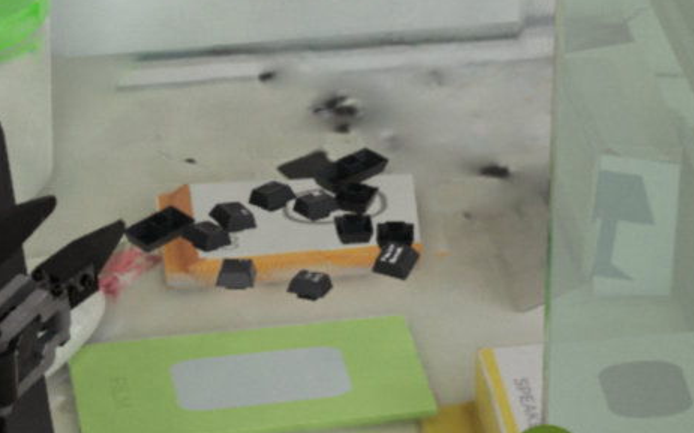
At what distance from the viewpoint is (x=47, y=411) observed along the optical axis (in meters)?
1.57

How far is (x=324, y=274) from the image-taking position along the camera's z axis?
167.7 centimetres

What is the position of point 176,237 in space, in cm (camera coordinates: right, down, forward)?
(-8.3, 1.0, 171.7)

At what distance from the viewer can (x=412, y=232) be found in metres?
1.71

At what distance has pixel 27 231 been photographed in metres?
1.50

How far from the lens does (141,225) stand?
1718 mm

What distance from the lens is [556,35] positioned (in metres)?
1.39

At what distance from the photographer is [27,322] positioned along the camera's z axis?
1411 millimetres

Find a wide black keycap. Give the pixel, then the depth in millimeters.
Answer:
(344, 171), 1757 millimeters

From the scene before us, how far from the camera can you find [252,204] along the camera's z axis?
1741 mm
